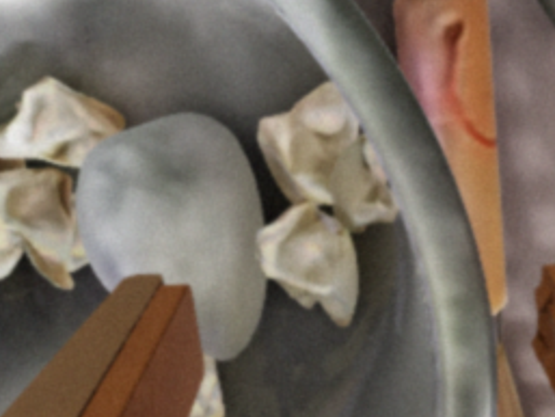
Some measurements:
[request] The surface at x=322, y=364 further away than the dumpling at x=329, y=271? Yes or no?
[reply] Yes.
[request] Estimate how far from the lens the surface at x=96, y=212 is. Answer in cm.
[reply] 19.2
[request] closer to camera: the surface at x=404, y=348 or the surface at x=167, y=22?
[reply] surface at x=404, y=348
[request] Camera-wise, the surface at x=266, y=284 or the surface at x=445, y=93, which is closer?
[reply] surface at x=445, y=93
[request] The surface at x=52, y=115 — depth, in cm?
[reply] 22.7
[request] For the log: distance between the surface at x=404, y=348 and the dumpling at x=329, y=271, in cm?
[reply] 3.5
